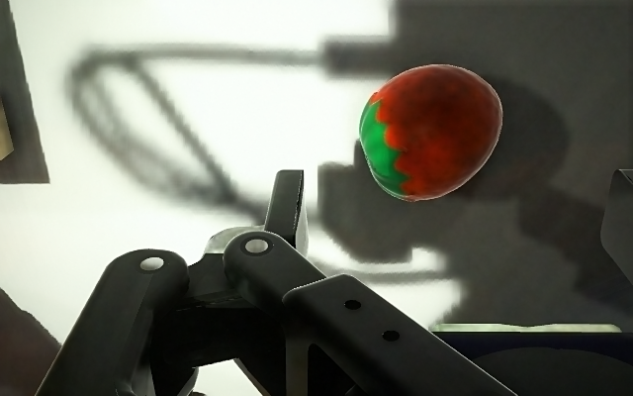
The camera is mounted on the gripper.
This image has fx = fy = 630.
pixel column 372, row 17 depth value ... 8.6 inches
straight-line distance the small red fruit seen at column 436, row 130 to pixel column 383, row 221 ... 2.7 inches
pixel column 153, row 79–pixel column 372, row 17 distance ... 3.2 inches
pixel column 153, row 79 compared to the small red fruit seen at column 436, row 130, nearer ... the small red fruit seen at column 436, row 130
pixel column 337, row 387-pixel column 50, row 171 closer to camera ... pixel column 337, row 387
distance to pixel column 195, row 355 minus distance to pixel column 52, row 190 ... -5.3 inches
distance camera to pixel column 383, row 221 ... 10.0 inches
